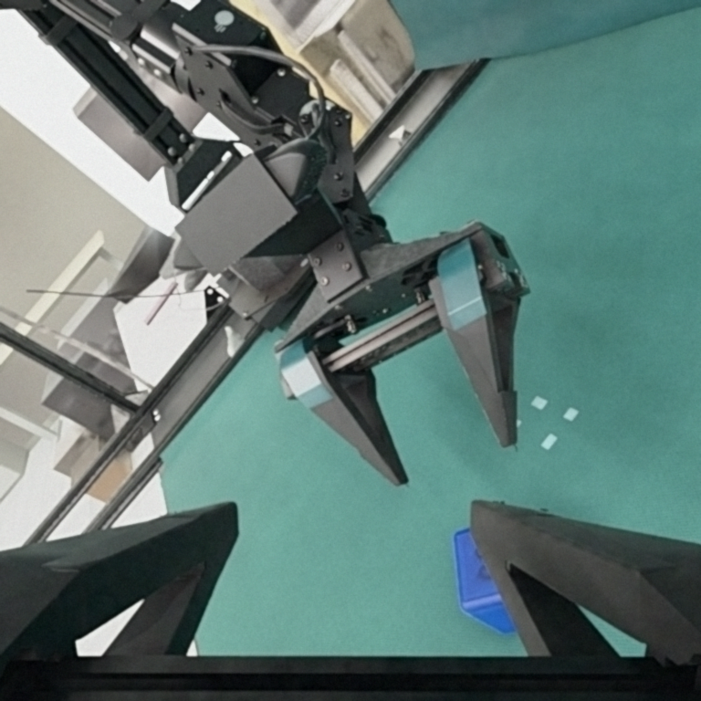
Query: Camera distance of the spot at (122,640) (mm)? Use a full sentence.
Result: The distance between the lens and the spot at (122,640) is 115 millimetres.
Query: Work out how far the spot at (528,501) is from the spot at (660,690). (in mm) Use a full sentence.
Result: The distance of the spot at (528,501) from the spot at (660,690) is about 238 millimetres.
Query: Order the spot at (253,90) and the spot at (660,690) by distance to the camera: which is closest? Use a full sentence.
Result: Of the spot at (253,90) and the spot at (660,690), the lower depth value goes to the spot at (660,690).
Query: What's the distance between the spot at (47,44) and the spot at (253,90) (mm)? Use a full sentence.
Result: A string stretched from the spot at (47,44) to the spot at (253,90) would measure 278 millimetres.
Query: For the spot at (190,136) and the spot at (47,44), whose distance to the camera is larger? Use a full sentence.
Result: Out of the spot at (190,136) and the spot at (47,44), the one further from the camera is the spot at (190,136).
Query: What's the z-distance of the spot at (528,501) from the camera (mm)? Use a full sentence.
Result: The picture puts the spot at (528,501) at a depth of 301 millimetres.
